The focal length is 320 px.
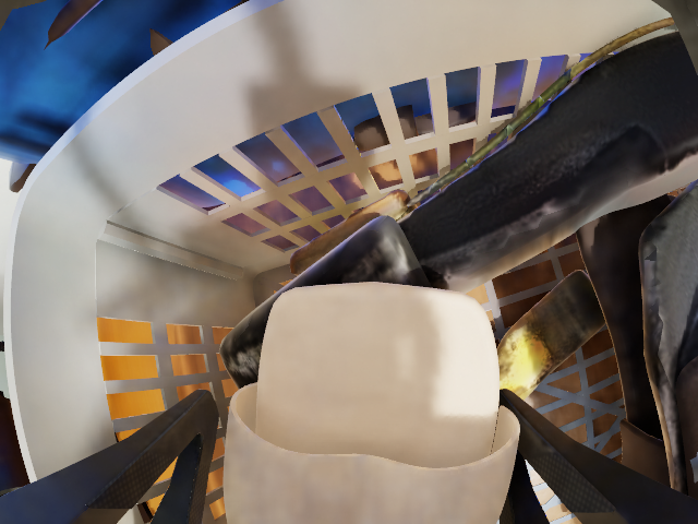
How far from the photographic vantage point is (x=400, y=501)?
64mm

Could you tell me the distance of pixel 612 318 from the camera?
3.34 inches

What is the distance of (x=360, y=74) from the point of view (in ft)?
0.229

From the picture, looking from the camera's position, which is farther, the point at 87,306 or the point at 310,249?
the point at 310,249

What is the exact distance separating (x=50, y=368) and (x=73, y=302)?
2.5 cm

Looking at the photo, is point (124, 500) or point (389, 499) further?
point (389, 499)

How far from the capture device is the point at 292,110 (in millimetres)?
77

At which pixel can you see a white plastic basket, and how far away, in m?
[132, 230], 0.105 m

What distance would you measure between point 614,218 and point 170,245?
0.595ft

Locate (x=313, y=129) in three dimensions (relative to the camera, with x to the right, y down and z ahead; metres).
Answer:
(-0.017, -0.065, 0.147)

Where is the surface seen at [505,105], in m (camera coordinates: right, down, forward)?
(0.097, -0.097, 0.164)

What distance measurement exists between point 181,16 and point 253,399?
12.1cm

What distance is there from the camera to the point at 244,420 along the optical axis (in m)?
0.095

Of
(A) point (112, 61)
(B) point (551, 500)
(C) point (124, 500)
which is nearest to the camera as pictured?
(C) point (124, 500)

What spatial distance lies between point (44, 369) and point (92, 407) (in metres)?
0.021

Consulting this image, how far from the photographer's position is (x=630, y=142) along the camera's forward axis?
0.061 meters

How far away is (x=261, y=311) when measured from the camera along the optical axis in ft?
0.343

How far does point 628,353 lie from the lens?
80 millimetres

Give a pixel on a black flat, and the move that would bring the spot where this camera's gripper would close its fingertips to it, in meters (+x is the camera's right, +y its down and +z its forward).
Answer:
[590, 131], offset (0.071, -0.086, -0.023)
